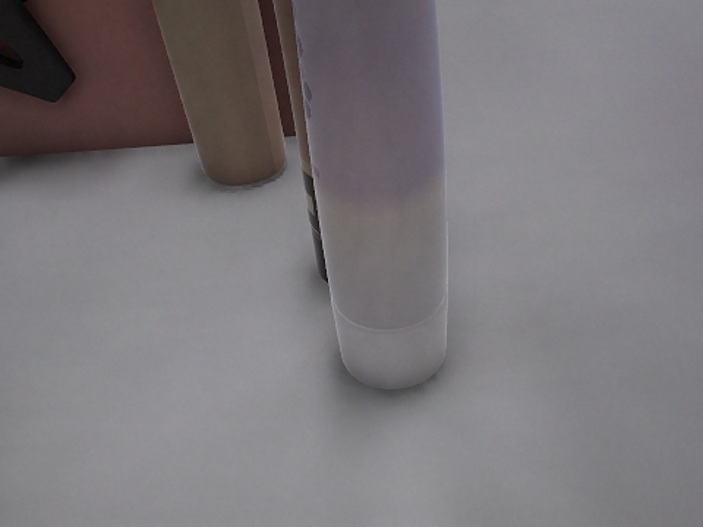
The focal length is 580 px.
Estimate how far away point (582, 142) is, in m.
0.211
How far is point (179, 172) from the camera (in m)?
0.213
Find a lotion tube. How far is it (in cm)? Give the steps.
Location: (363, 198)
Endpoints: (312, 167), (444, 157)
Apparent size = sqrt((444 - 312)^2 + (167 - 157)^2) = 132 px
Physical size: about 2.3 cm
Depth = focal length * physical size / apparent size = 580 * 2.3 / 132 = 10.1 cm
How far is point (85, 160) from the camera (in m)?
0.225
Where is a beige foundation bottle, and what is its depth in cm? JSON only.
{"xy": [195, 35], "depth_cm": 16.8}
